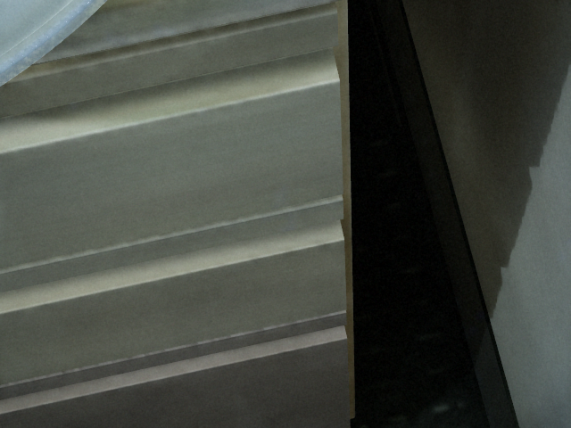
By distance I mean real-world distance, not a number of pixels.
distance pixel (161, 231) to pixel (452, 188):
466 mm
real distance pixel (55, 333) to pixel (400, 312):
474 mm
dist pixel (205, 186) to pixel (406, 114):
612 mm
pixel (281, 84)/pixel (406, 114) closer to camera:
pixel (281, 84)
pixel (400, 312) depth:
1049 mm
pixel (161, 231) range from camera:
526 mm
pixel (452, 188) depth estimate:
966 mm
